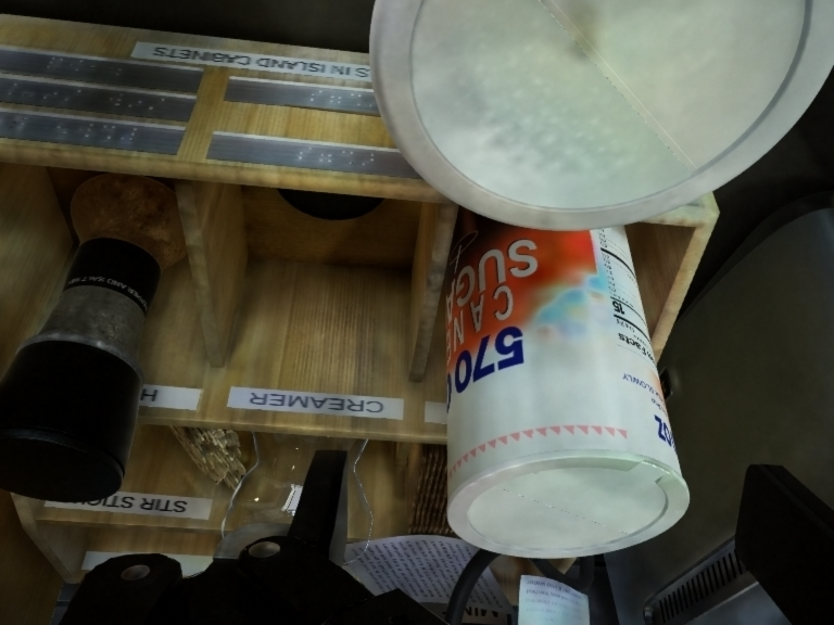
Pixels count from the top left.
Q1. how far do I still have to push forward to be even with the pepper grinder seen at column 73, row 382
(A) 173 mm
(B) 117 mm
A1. (B) 117 mm

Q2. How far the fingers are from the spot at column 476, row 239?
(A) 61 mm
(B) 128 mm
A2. (B) 128 mm

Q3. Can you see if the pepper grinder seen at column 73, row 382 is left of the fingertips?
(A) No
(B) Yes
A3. (B) Yes

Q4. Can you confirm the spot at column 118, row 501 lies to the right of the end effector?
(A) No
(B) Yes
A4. (A) No

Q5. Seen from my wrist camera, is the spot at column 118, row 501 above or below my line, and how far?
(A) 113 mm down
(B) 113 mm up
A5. (A) 113 mm down

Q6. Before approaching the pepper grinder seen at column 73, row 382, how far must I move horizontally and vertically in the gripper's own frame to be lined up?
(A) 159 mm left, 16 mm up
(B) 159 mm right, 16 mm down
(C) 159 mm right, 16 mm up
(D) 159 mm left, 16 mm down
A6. (D) 159 mm left, 16 mm down

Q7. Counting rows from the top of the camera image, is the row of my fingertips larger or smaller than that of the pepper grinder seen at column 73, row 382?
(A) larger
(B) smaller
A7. (A) larger

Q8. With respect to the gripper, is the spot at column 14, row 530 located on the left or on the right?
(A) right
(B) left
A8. (B) left

